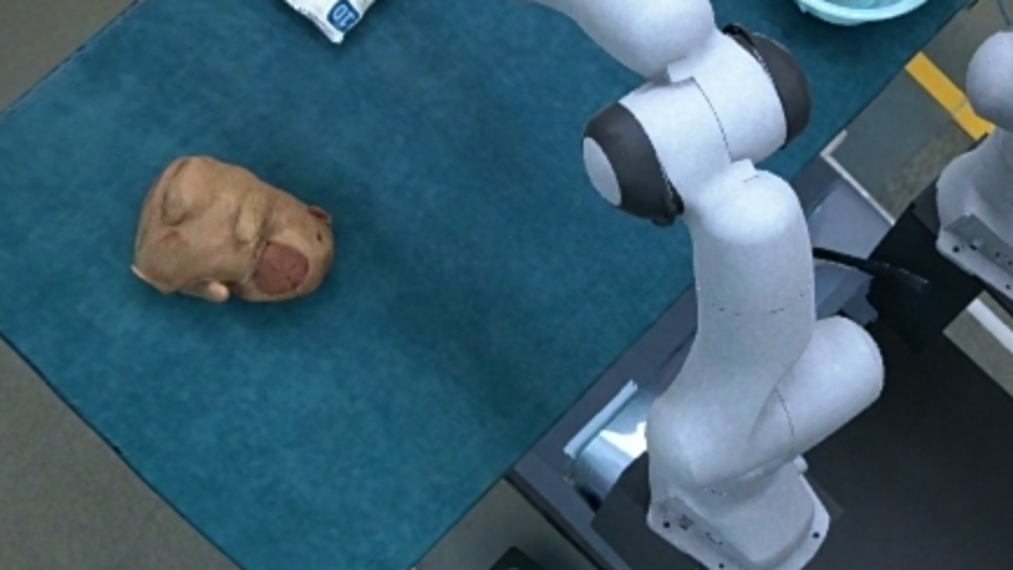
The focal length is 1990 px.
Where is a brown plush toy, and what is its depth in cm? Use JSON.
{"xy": [211, 234], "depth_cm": 219.4}
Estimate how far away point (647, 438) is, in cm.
195.9
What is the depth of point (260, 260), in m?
2.208
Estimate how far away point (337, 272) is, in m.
2.319
